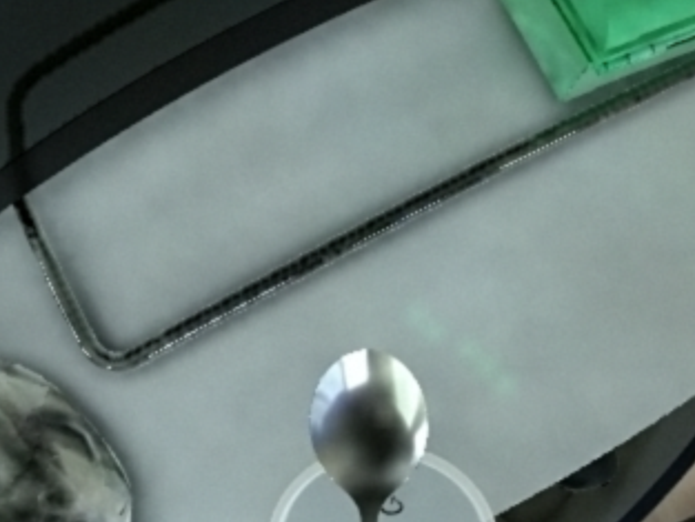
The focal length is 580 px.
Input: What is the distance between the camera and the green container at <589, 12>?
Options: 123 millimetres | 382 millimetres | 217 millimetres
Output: 217 millimetres
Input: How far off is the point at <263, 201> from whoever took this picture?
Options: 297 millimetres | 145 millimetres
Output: 297 millimetres
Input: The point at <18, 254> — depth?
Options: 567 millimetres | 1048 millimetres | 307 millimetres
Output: 307 millimetres
